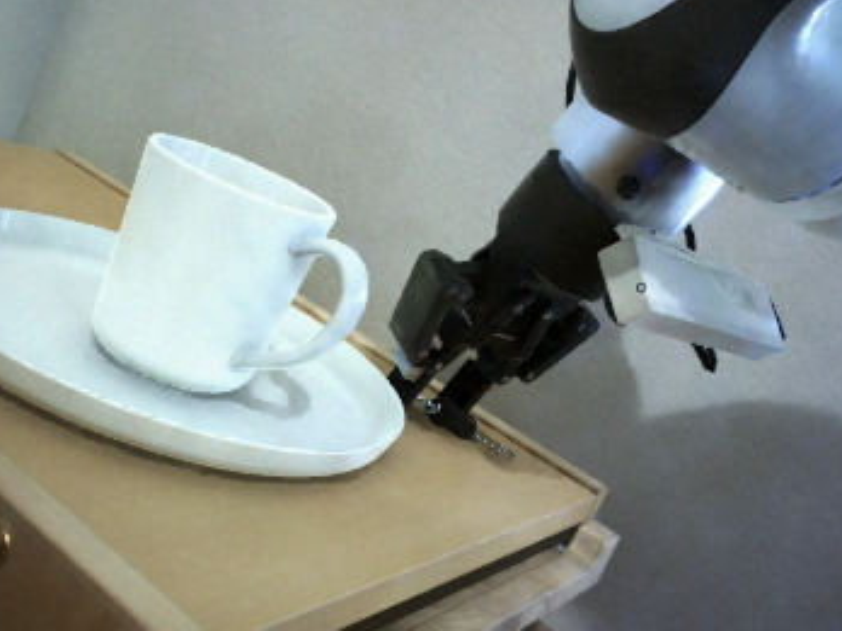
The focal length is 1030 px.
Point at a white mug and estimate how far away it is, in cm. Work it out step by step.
Position in the image: (180, 293)
Edges: (116, 243), (357, 319)
Size in the image = √((357 - 116)² + (319 - 243)²) = 253 px
True size ≈ 11.5 cm
Distance from the camera = focal length × true size / size in the image = 1030 × 11.5 / 253 = 46.8 cm
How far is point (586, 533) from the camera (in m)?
0.614
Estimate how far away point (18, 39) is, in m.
1.022
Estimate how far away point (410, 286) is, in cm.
54.7
